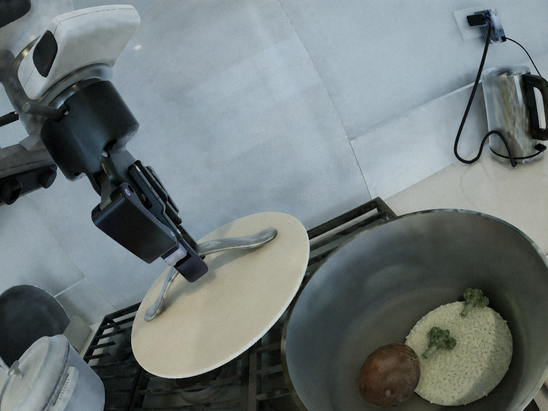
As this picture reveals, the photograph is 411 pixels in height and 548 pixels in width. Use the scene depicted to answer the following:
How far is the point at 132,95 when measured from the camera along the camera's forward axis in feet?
1.374

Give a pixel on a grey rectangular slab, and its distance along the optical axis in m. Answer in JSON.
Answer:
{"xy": [79, 332], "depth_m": 0.597}

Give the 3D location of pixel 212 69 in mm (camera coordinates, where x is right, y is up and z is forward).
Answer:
(-108, 240, 412)

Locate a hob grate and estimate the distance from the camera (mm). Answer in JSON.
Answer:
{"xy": [93, 347], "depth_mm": 477}

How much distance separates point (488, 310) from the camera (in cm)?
17.6

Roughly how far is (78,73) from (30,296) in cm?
86.5

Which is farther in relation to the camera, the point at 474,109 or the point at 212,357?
the point at 474,109

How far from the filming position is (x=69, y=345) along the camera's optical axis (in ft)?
1.028

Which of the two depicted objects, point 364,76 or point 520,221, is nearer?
point 520,221

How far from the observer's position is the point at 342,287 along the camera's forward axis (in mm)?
242

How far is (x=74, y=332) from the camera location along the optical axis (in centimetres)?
58.1

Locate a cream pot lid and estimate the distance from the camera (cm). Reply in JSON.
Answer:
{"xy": [249, 268], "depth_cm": 21.2}

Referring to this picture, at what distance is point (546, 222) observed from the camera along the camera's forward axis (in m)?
0.244

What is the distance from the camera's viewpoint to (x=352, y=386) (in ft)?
0.672

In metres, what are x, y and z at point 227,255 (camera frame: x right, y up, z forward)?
(-0.046, -0.049, 0.250)

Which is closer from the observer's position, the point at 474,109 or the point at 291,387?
the point at 291,387

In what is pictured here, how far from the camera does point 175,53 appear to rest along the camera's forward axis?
394 millimetres

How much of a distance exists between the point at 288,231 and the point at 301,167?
0.931ft

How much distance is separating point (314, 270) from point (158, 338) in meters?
0.149

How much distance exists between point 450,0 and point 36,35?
70.4 centimetres
